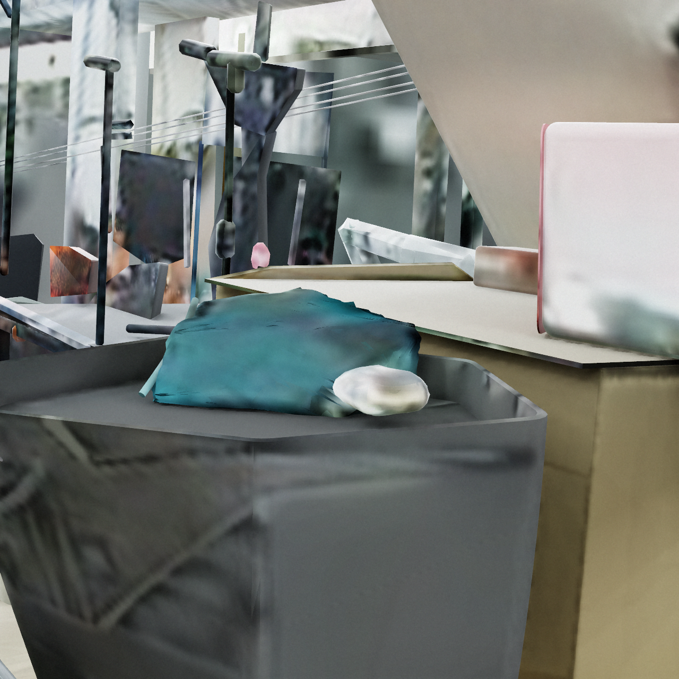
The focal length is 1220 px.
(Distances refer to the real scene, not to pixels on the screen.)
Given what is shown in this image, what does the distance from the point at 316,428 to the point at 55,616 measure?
0.702 feet

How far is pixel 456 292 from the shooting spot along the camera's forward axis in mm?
1426

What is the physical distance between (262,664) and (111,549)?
0.391ft

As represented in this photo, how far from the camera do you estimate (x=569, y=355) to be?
3.051 feet

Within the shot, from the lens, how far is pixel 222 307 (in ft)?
3.159

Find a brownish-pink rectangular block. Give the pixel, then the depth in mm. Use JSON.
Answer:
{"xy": [523, 270], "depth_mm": 1461}

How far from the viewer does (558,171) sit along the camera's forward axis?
1002 mm

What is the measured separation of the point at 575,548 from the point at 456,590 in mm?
207

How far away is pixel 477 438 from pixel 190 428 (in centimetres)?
21.3

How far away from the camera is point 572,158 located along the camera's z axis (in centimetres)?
99.1

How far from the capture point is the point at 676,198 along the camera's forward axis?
36.30 inches

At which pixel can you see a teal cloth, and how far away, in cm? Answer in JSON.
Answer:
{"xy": [291, 341], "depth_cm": 92.7}

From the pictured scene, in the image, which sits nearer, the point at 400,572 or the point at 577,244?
the point at 400,572

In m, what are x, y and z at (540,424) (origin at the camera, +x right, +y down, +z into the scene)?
(0.126, 0.053, 0.762)

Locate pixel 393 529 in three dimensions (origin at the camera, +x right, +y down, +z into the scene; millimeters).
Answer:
(32, 114, 729)

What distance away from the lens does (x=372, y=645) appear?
0.735 m

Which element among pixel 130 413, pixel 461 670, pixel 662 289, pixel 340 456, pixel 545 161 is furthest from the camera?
pixel 545 161

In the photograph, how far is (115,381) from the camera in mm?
986

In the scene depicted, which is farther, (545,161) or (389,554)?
(545,161)
